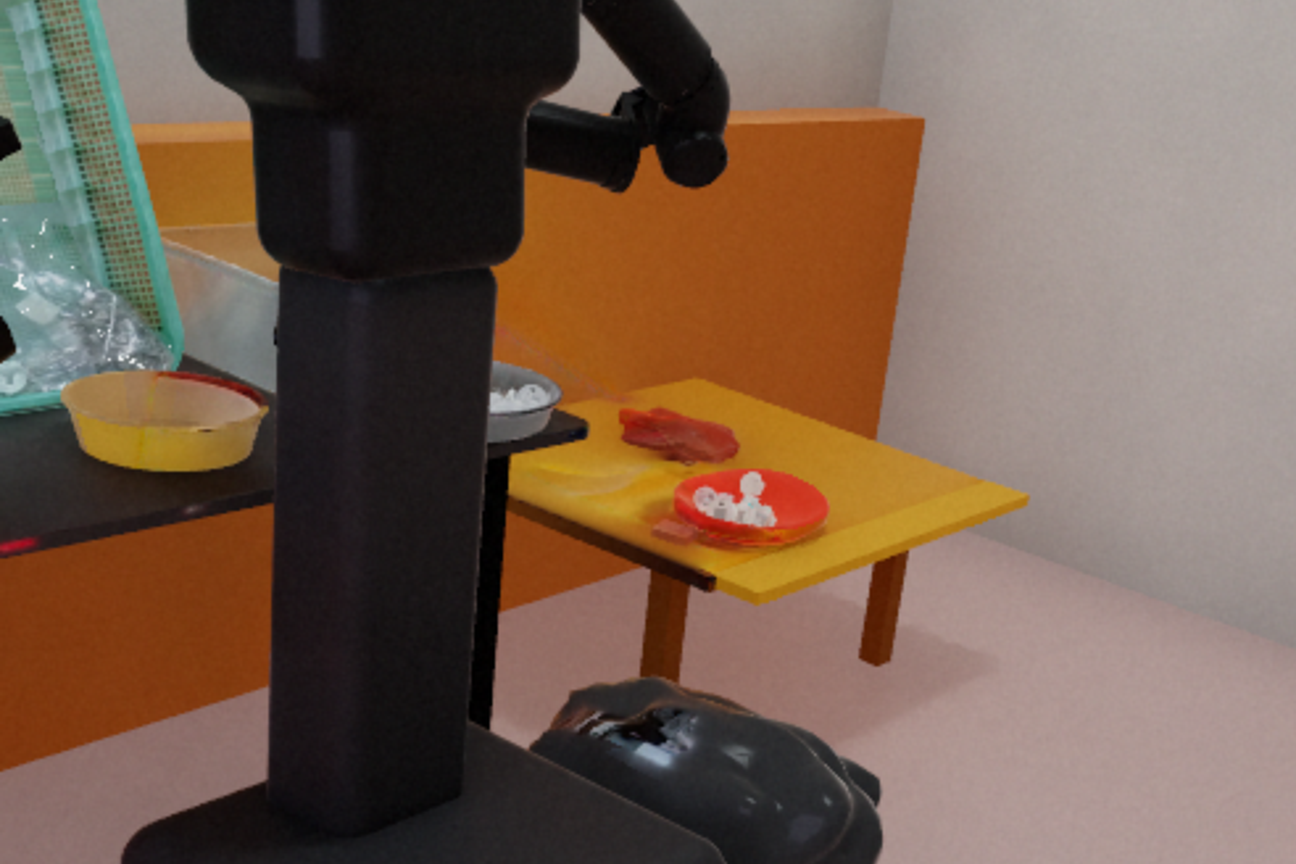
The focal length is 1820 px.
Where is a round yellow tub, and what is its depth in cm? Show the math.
Pixel: (204, 435)
Endpoints: (71, 421), (260, 421)
Size in the image = 260 - 71 = 189 px
True size ≈ 18.4 cm
Depth = focal length × true size / size in the image = 1820 × 18.4 / 189 = 177.2 cm
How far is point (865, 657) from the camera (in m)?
3.076
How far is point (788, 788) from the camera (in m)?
2.098
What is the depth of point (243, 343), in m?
2.139
